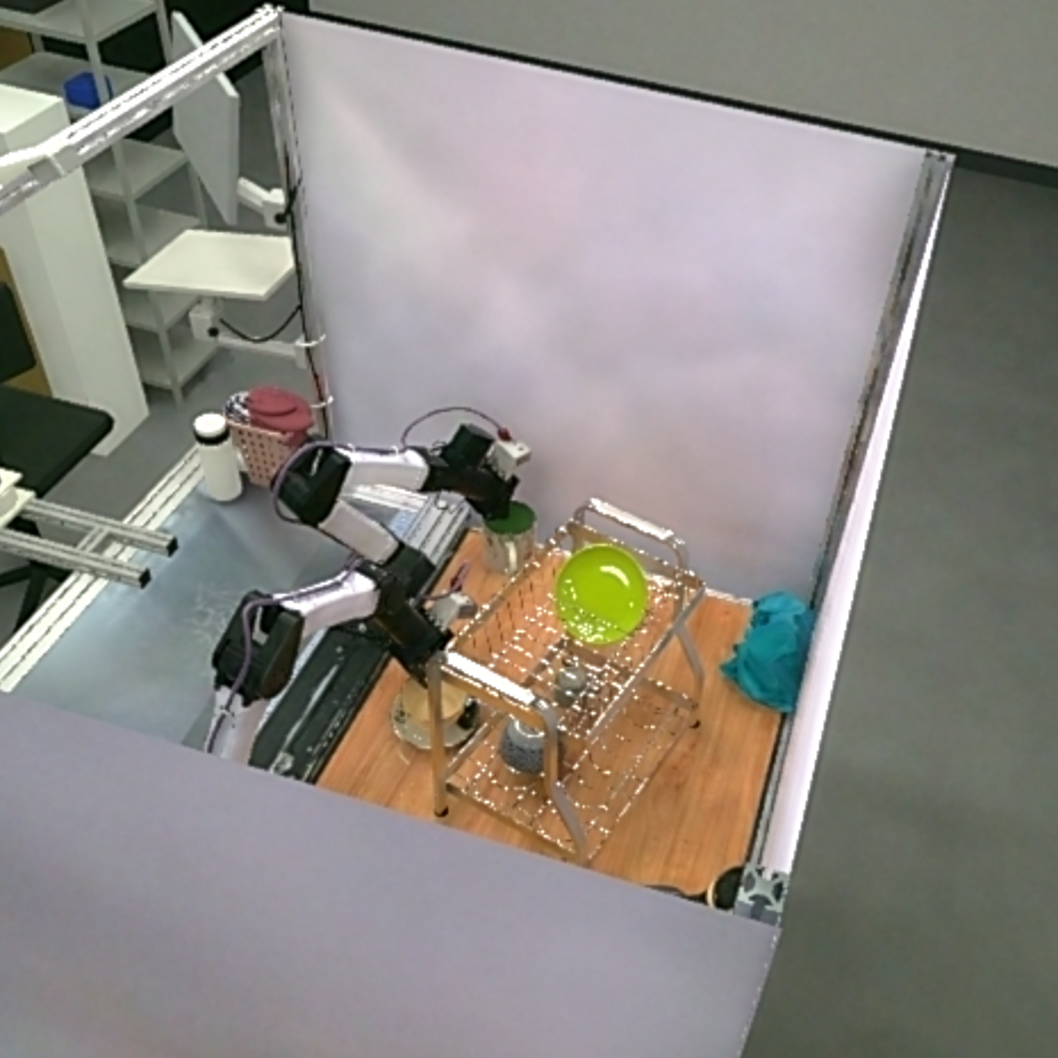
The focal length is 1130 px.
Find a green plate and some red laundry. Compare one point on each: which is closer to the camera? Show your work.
Green plate: pixel (594, 588), depth ≈ 173.2 cm
Red laundry: pixel (267, 408), depth ≈ 216.9 cm
Depths: 173.2 < 216.9
Closer: green plate
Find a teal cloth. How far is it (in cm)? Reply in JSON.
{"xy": [777, 624], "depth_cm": 208.7}
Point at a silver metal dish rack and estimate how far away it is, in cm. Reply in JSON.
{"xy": [515, 695], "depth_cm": 149.5}
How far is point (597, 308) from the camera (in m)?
1.956
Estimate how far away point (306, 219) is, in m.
1.986
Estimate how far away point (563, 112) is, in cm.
173.6
